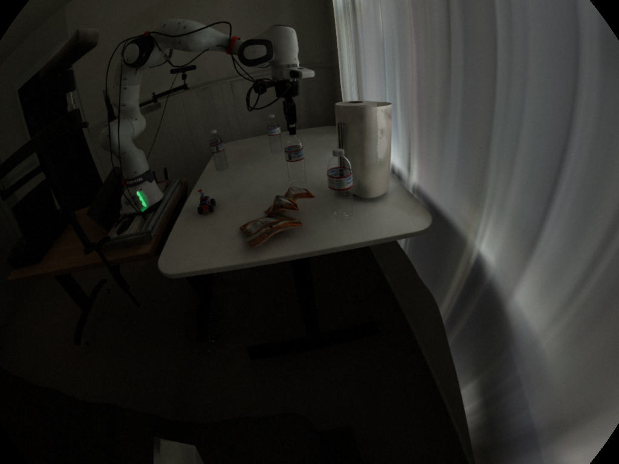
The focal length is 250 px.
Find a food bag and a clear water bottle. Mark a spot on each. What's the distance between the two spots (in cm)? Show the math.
Food bag: pixel (255, 232), depth ≈ 63.7 cm
Clear water bottle: pixel (295, 155), depth ≈ 79.2 cm
Gap across the image ≈ 26.9 cm
Depth gap = 79.2 − 63.7 = 15.5 cm
Straight-line distance = √(gap across the image² + depth gap²) = √(26.9² + 15.5²) = 31.0 cm
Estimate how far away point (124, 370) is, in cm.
101.9
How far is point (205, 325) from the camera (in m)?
1.142
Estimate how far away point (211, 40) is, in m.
0.593
